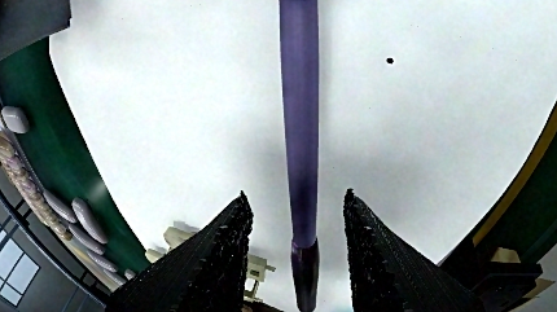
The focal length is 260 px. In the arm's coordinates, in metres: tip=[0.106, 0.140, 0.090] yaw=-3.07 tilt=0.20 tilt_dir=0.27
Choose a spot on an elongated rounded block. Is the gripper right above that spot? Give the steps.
Elongated rounded block: pixel (21, 126)
Where the gripper would land: (303, 186)
Offset right in the image ~ -0.375 m
Offset up in the image ~ 0.010 m
Image right, in the arm's axes = (cos(yaw), sin(yaw)) = (cos(-3.07), sin(-3.07)) = (-0.997, -0.072)
Image up, in the arm's axes = (-sin(yaw), cos(yaw)) = (0.072, -0.997)
Move = offset right * image right + offset up * image up = -0.375 * (-0.997, -0.072) + 0.010 * (0.072, -0.997) = (0.375, 0.017) m
New position = tip + move = (0.106, 0.140) + (0.375, 0.017) = (0.481, 0.157) m
Distance to move = sqrt(0.375**2 + 0.017**2) = 0.375 m
Lined up (within 0.02 m)? 0.375 >= 0.02, so no
